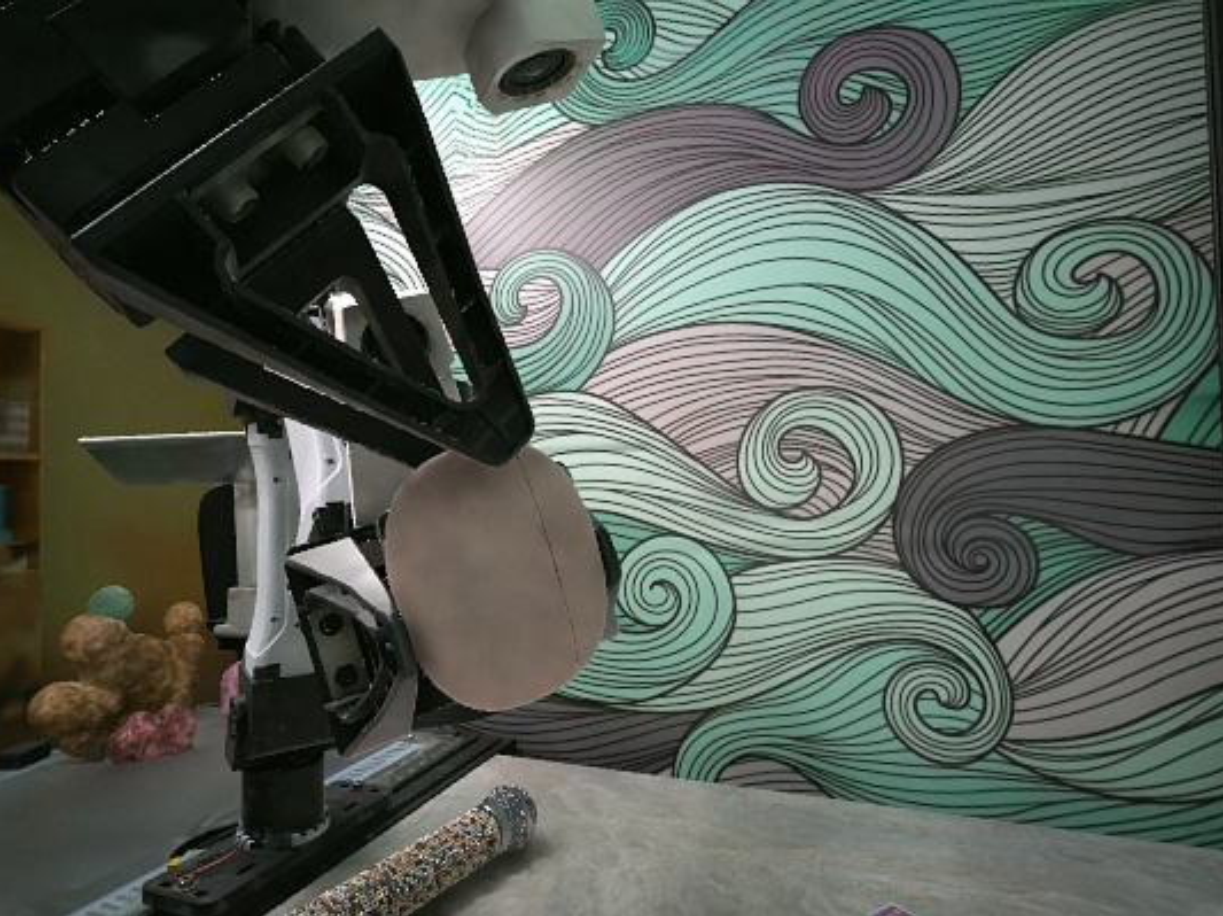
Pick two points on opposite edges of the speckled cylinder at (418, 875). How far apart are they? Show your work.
Real span ~ 3.8 cm
Endpoints: (403, 849), (432, 897)
Apparent span = sqrt((432 - 403)**2 + (897 - 849)**2) = 56 px
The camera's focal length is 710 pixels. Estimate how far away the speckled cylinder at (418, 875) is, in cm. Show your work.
Distance = focal length * real span / apparent span = 710 * 3.8 / 56 = 48.2 cm
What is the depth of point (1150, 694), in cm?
63.1
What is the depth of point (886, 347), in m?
0.724
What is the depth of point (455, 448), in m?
0.141
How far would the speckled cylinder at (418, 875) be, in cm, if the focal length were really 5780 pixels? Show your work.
Distance = focal length * real span / apparent span = 5780 * 3.8 / 56 = 392.2 cm
